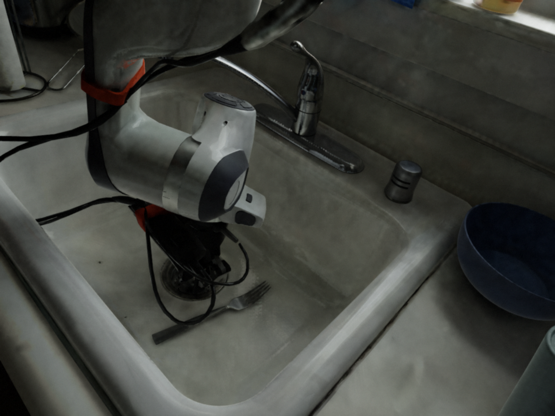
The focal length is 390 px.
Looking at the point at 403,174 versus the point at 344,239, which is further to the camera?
the point at 344,239

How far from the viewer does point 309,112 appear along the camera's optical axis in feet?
2.126

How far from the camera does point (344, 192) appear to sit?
611 millimetres

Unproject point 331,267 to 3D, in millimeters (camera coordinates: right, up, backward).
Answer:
(94, -104, -678)

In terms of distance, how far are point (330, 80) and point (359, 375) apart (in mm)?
548

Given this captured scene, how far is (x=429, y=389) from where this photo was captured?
38.6cm

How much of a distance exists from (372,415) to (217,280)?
13.56 inches

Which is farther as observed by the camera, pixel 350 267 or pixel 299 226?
pixel 299 226

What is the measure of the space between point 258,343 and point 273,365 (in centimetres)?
4.3

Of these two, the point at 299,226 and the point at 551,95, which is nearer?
the point at 551,95

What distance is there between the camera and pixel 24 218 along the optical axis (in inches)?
17.93

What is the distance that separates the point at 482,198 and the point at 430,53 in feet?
0.810

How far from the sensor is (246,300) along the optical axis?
65.8 centimetres

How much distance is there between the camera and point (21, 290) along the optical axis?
402 mm

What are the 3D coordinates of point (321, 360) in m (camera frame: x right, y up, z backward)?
(0.043, -0.147, -0.373)

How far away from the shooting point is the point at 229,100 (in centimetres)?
48.2

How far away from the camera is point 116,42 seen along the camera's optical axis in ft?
1.026
